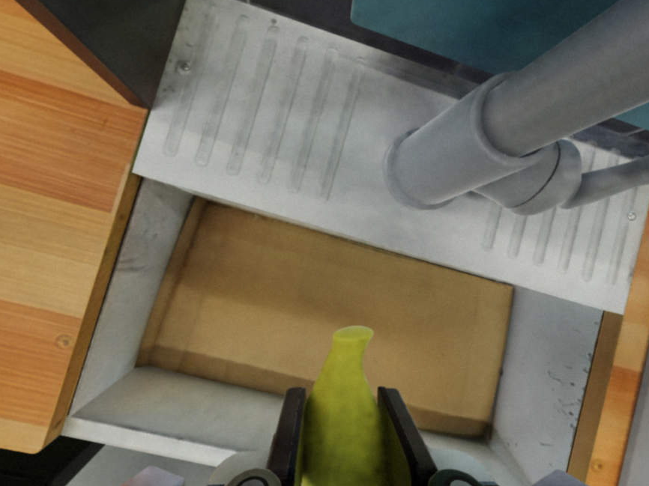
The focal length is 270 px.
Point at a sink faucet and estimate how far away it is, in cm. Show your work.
Pixel: (597, 61)
Edges: (585, 24), (642, 104)
Apparent size = sqrt((642 - 585)^2 + (104 - 24)^2) = 98 px
Actual size ≈ 2.2 cm
Depth = focal length * actual size / apparent size = 270 * 2.2 / 98 = 6.1 cm
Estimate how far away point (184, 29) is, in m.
0.156
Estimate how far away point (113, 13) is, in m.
0.114
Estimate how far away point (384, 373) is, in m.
0.247
